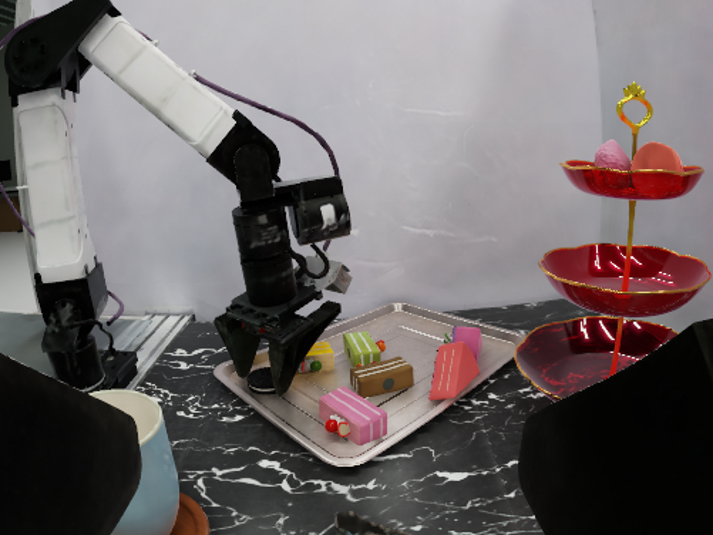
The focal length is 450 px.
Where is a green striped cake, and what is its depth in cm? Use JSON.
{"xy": [365, 353], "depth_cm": 51.5}
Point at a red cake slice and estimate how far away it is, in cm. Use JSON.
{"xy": [447, 379], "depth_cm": 44.4}
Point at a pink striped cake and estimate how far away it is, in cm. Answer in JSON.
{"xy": [342, 410], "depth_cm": 39.6}
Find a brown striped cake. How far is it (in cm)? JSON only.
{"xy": [363, 377], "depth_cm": 46.3}
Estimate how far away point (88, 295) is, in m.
0.403
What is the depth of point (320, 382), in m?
0.503
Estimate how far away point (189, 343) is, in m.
0.616
